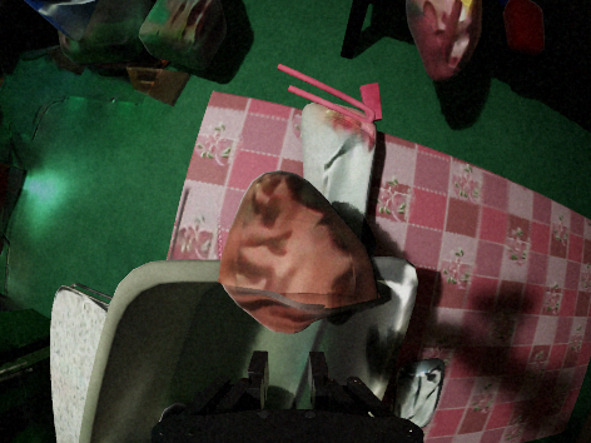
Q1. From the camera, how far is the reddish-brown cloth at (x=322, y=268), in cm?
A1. 23.5

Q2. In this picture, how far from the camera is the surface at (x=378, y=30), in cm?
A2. 130.6

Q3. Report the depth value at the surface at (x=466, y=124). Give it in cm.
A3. 127.5

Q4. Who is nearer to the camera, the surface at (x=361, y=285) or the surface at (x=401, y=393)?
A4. surface at (x=361, y=285)

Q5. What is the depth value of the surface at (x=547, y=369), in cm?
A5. 54.7

